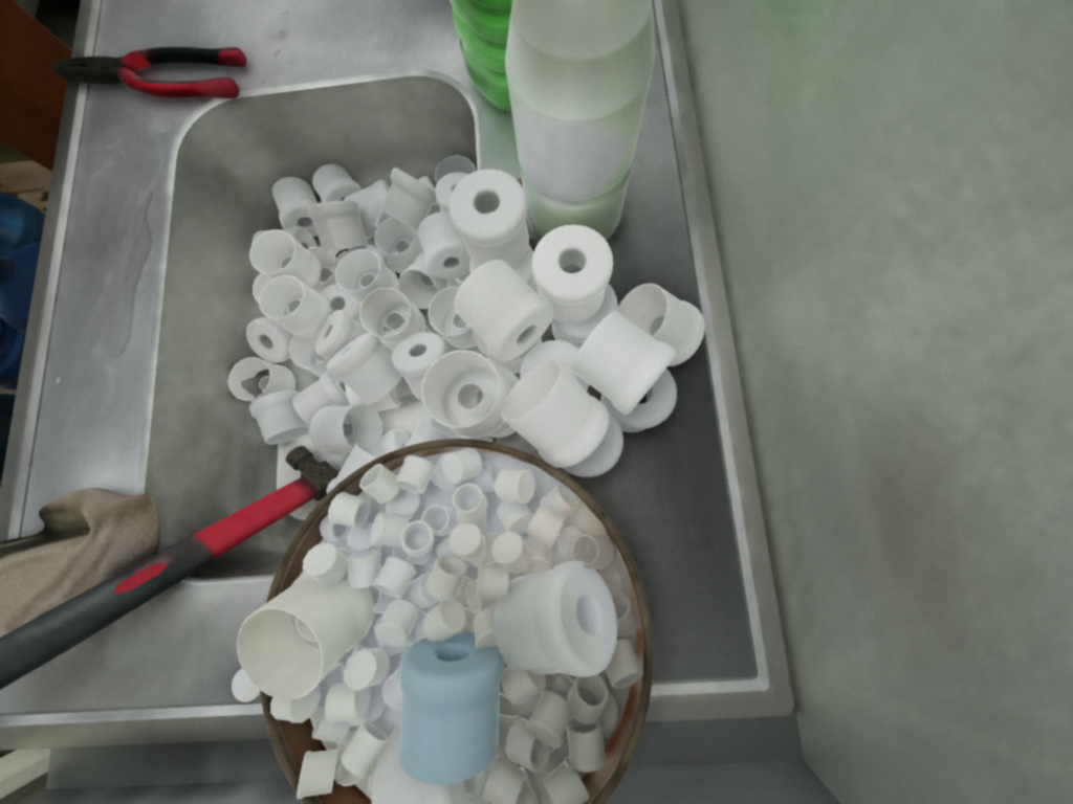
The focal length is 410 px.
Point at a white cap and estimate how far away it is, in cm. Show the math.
Location: (573, 425)
Edges: (530, 442), (583, 387)
Size in pixels = √((583 − 530)² + (442 − 387)²) = 76 px
Actual size ≈ 5.1 cm
Depth = focal length × actual size / size in pixels = 410 × 5.1 / 76 = 27.5 cm
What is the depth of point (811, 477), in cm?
28.0
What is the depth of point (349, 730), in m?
0.274
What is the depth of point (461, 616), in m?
0.268
